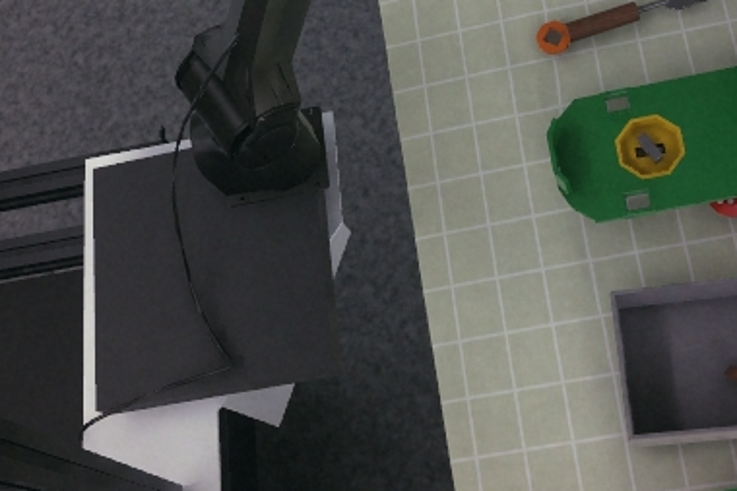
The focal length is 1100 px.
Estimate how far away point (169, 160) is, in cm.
101.2
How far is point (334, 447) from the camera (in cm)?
166.6
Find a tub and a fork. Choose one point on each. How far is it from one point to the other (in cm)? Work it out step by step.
Tub: pixel (679, 387), depth ≈ 85.3 cm
Fork: pixel (615, 14), depth ≈ 96.1 cm
Difference in the image plane ≈ 30.4 cm
Depth difference = 96.1 - 85.3 = 10.8 cm
Straight-line distance = sqrt(difference in the image plane^2 + depth difference^2) = sqrt(30.4^2 + 10.8^2) = 32.3 cm
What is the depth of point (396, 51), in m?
1.018
